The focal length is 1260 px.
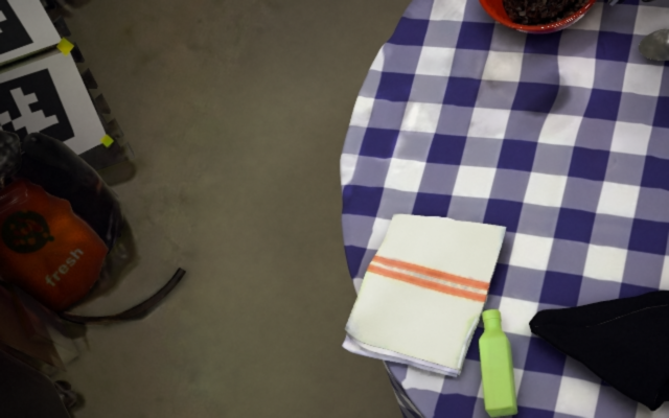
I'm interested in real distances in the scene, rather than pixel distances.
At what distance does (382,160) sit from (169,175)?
1052 mm

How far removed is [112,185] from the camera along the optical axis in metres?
2.589

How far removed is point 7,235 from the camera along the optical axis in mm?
2232

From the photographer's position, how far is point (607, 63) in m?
1.546

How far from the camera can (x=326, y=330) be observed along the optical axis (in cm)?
232.1

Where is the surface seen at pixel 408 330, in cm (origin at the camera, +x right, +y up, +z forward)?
(8.5, -14.1, 145.4)

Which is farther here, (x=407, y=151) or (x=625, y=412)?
(x=407, y=151)

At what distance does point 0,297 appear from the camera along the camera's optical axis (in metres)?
2.318

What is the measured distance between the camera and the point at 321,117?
2.510 m

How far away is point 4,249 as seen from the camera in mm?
2255

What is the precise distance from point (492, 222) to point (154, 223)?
1.158 meters

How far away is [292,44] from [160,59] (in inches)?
11.68

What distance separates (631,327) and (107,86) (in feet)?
5.321

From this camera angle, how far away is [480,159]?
1.544 m

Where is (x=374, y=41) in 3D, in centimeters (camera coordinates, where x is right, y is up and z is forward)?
(8.2, 34.0, 254.6)

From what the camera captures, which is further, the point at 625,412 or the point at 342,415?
the point at 342,415

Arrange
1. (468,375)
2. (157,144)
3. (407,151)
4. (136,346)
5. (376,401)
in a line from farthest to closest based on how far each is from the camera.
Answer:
1. (157,144)
2. (136,346)
3. (376,401)
4. (407,151)
5. (468,375)
